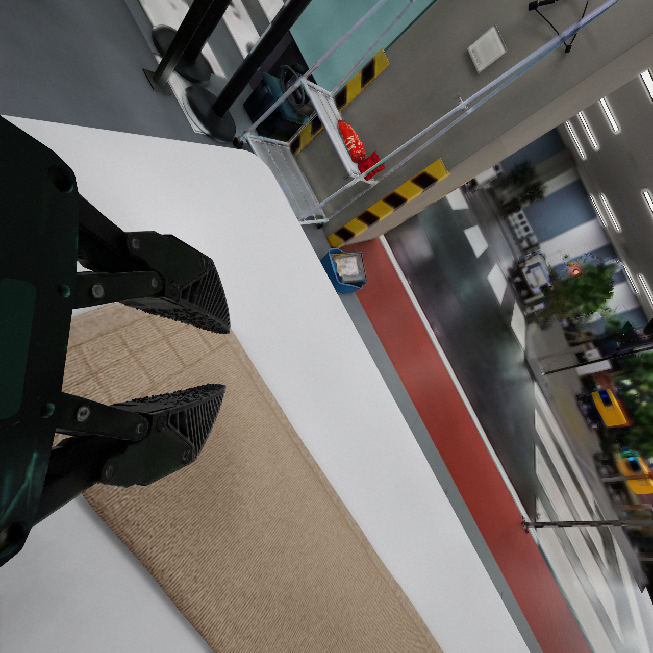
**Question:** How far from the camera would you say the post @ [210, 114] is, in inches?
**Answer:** 67.3 in.

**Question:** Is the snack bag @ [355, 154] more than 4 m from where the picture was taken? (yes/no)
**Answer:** No.

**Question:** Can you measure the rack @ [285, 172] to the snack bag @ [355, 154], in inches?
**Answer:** 17.8 in.

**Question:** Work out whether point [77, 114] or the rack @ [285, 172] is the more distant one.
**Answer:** The rack @ [285, 172].

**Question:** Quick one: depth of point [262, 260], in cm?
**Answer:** 41.2 cm.

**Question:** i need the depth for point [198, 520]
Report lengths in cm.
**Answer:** 24.8 cm.

